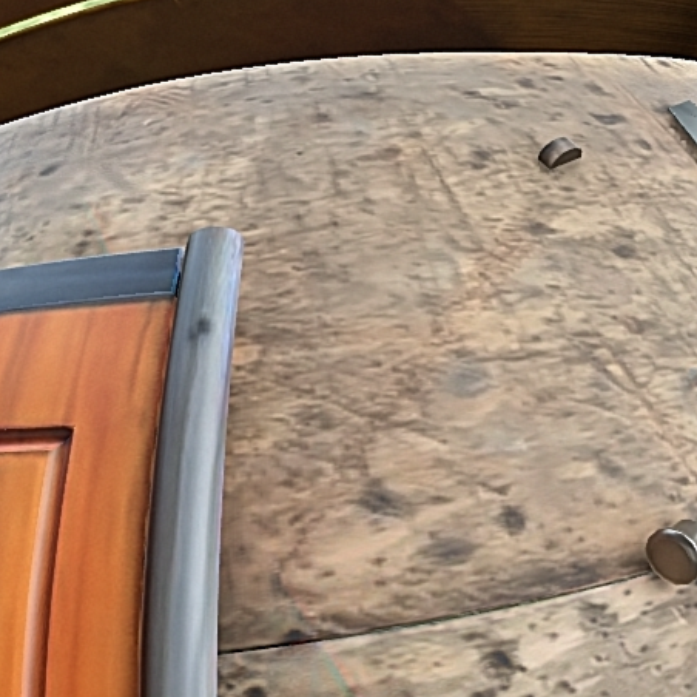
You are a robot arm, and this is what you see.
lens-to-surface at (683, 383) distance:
8.6 inches.
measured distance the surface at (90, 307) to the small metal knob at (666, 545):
8.7 inches.
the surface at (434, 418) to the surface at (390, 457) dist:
0.8 inches.
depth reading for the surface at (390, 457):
8.1 inches.
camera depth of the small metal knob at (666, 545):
6.7 inches.
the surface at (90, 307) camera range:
8.7 inches.
